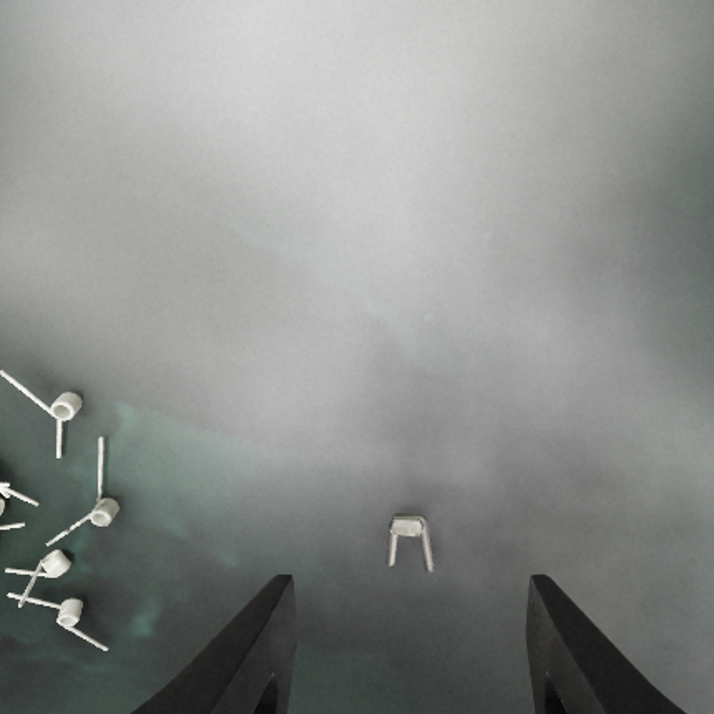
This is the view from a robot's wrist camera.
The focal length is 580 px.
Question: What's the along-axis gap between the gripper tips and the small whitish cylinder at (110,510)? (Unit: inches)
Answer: Approximately 1.2 inches.

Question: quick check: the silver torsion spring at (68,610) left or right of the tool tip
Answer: Left.

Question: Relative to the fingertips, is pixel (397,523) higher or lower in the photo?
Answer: Higher.

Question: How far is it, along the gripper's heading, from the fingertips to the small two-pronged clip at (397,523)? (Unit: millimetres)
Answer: Approximately 30 millimetres.

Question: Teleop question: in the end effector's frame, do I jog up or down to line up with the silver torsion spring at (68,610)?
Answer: Down.

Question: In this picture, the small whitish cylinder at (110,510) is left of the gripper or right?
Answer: Left.

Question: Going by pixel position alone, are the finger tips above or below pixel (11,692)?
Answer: Above.

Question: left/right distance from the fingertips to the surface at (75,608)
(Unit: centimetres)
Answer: Left 8.1 centimetres.

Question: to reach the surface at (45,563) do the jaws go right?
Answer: No.

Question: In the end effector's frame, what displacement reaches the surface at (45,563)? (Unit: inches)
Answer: Left 3.3 inches / down 0.7 inches / forward 1.1 inches.

